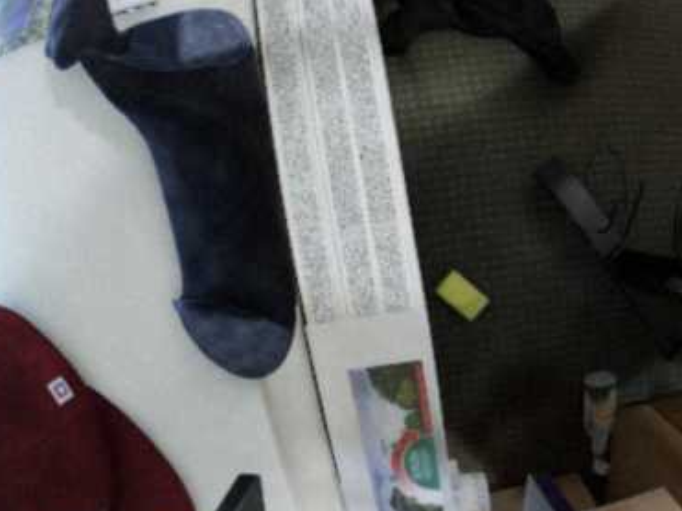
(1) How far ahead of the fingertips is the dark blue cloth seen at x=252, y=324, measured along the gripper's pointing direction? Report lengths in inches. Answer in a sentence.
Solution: In the gripper's forward direction, the gap from the tips to the dark blue cloth seen at x=252, y=324 measures 3 in.
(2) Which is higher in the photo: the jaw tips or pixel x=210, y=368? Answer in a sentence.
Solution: Pixel x=210, y=368 is higher in the photo.
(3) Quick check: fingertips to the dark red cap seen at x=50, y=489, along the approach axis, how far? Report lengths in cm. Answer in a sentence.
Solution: Looking down the gripper's axis, the fingertips are behind the dark red cap seen at x=50, y=489 by 6 cm.
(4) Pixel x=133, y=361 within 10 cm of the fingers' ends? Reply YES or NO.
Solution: NO
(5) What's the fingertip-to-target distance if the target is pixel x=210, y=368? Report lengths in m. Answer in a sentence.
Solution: The Euclidean distance from the gripper fingertips to pixel x=210, y=368 is 0.17 m.
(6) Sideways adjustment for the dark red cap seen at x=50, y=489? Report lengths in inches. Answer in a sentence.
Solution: Compared with the fingertips, the dark red cap seen at x=50, y=489 sits off to the side by 9 in left.
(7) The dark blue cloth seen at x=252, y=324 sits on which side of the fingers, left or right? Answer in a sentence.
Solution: The lateral correction needed for the dark blue cloth seen at x=252, y=324 is to the left.
